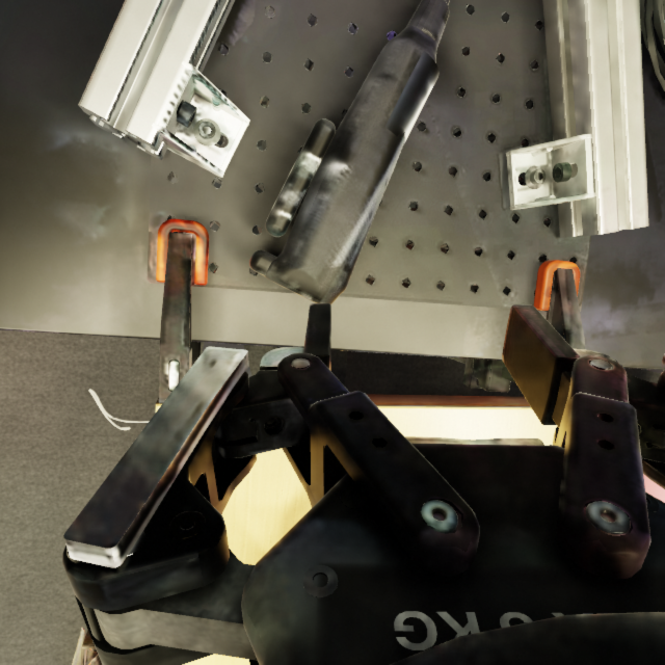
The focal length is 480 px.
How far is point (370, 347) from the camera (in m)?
0.34
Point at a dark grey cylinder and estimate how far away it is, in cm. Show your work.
Pixel: (410, 68)
Edge pixels: (290, 290), (403, 30)
Apparent span = sqrt((403 - 290)^2 + (290 - 30)^2) = 283 px
True span: about 16.2 cm
Depth = focal length * true span / apparent span = 480 * 16.2 / 283 = 27.5 cm
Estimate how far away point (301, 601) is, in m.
0.07
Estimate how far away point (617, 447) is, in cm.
8.8
